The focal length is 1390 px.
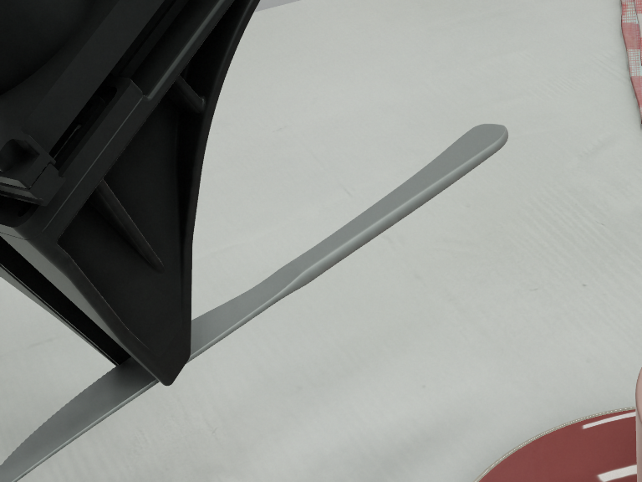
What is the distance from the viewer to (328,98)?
0.823 meters

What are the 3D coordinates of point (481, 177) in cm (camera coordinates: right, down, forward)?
(8.6, -3.4, 74.9)

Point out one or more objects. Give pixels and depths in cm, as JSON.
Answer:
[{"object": "grey table knife", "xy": [476, 151], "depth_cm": 48.8}]

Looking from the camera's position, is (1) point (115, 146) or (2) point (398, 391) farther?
(2) point (398, 391)

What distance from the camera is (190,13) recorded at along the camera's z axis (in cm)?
38.2

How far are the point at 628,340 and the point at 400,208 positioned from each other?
214 mm

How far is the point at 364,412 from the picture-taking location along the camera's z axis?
607mm

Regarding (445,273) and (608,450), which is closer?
(608,450)

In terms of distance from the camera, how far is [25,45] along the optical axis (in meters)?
0.352

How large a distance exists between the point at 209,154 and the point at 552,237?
0.658 ft

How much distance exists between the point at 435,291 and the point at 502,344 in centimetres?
4.9

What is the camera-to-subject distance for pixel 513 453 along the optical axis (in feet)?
1.806

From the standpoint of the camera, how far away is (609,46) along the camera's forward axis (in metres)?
0.859

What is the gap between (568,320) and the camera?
0.651m

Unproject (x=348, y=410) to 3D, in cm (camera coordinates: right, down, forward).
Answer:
(1.2, 7.4, 60.9)

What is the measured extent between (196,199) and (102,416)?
6.9cm

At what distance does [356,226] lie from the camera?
462mm

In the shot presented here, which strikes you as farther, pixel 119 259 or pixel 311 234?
pixel 311 234
